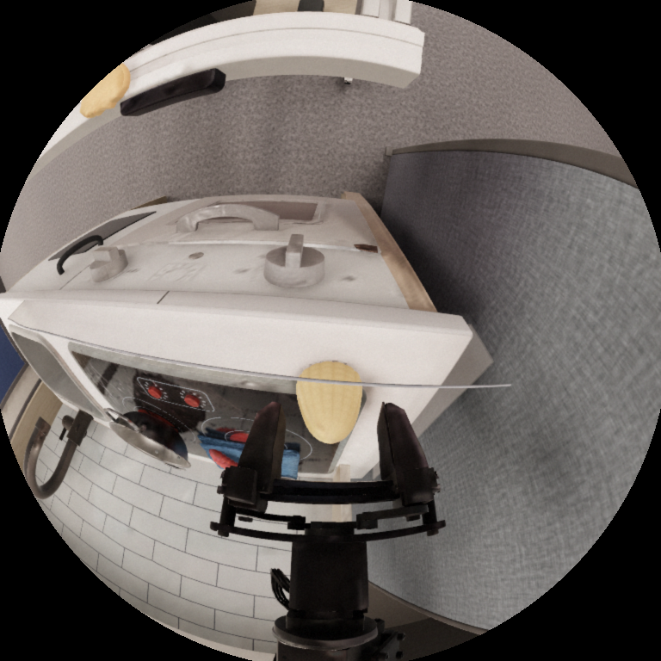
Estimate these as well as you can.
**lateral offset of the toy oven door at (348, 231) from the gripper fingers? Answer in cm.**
From here, 1.8 cm right.

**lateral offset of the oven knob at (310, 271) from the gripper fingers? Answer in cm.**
From here, 1.3 cm left.

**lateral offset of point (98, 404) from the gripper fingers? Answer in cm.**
From here, 31.8 cm left.

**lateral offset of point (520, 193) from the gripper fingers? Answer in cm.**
From here, 16.5 cm right.

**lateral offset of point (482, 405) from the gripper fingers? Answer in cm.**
From here, 14.6 cm right.

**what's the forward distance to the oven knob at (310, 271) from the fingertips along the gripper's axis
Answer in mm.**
Approximately 65 mm.

